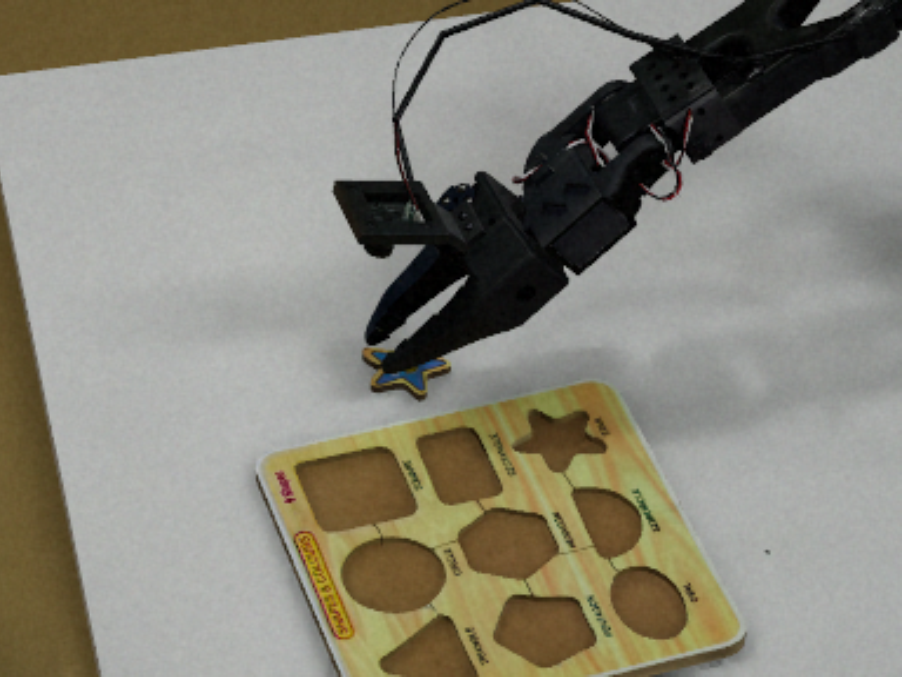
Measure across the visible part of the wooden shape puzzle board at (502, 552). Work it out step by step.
Real size ≈ 18.6 cm
Edges: (305, 597), (683, 512)
Size in pixels = sqrt((683 - 305)^2 + (597 - 512)^2) = 387 px
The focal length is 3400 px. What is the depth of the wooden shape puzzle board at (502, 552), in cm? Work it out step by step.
Distance = focal length * real size / size in pixels = 3400 * 18.6 / 387 = 163.4 cm
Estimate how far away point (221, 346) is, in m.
1.708
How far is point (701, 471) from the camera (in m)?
1.638
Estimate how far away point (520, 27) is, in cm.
190.3
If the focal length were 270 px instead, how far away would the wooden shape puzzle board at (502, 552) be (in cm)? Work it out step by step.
Distance = focal length * real size / size in pixels = 270 * 18.6 / 387 = 13.0 cm
